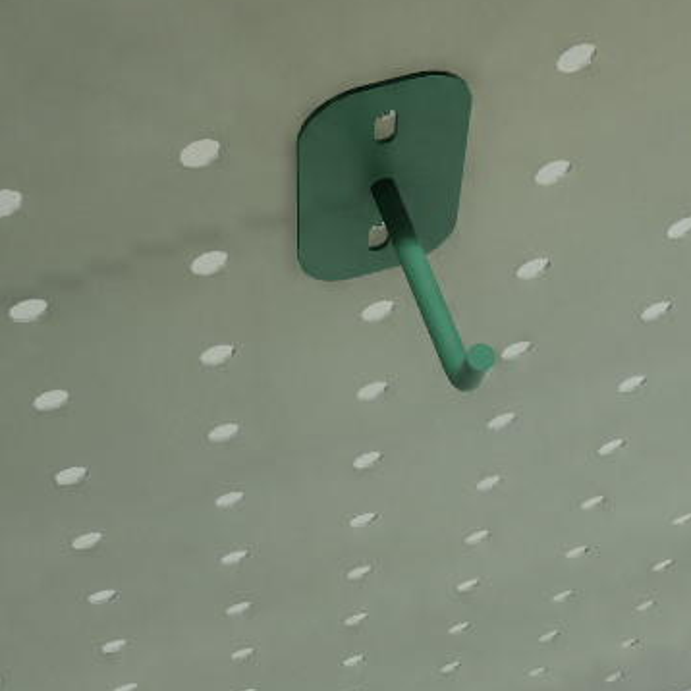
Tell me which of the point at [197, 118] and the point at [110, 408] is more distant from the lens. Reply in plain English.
The point at [110, 408] is the farther one.
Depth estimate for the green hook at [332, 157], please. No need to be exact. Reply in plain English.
Roughly 0.24 m from the viewpoint.
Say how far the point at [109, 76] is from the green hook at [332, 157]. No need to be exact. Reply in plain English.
Looks like 0.04 m.
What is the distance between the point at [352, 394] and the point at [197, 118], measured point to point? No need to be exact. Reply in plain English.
Roughly 0.09 m.
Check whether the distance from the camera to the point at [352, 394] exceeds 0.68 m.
nope
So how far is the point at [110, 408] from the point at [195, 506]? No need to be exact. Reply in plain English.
My estimate is 0.04 m.
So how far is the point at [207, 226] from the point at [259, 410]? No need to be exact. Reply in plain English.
Estimated: 0.06 m.
